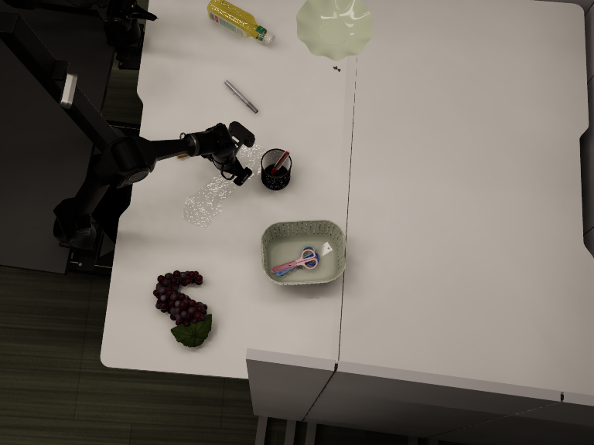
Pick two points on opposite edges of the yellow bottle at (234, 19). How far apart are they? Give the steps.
Real size ≈ 19.0 cm
Edges: (208, 4), (264, 36)
Size in the image = √((264 - 208)² + (36 - 4)²) = 64 px
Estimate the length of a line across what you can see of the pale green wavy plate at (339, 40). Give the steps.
Real size ≈ 22.4 cm
Edges: (297, 30), (373, 30)
Size in the image = 373 - 297 = 76 px
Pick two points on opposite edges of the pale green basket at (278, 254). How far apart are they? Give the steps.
Real size ≈ 22.5 cm
Edges: (260, 254), (346, 249)
Size in the image = √((346 - 260)² + (254 - 249)²) = 86 px
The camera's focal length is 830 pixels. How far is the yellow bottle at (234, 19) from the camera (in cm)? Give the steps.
Depth = focal length × real size / size in the image = 830 × 19.0 / 64 = 246.4 cm
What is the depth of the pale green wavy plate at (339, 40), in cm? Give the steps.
Depth = focal length × real size / size in the image = 830 × 22.4 / 76 = 244.6 cm
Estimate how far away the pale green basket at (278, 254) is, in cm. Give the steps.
Depth = focal length × real size / size in the image = 830 × 22.5 / 86 = 217.2 cm
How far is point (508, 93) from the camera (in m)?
2.422
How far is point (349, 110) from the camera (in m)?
2.386
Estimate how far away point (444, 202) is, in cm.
231.3
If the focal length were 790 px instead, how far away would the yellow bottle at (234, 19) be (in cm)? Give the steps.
Depth = focal length × real size / size in the image = 790 × 19.0 / 64 = 234.5 cm
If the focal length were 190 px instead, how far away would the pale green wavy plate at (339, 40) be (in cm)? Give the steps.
Depth = focal length × real size / size in the image = 190 × 22.4 / 76 = 56.0 cm
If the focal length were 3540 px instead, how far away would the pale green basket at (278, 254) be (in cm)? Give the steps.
Depth = focal length × real size / size in the image = 3540 × 22.5 / 86 = 926.2 cm
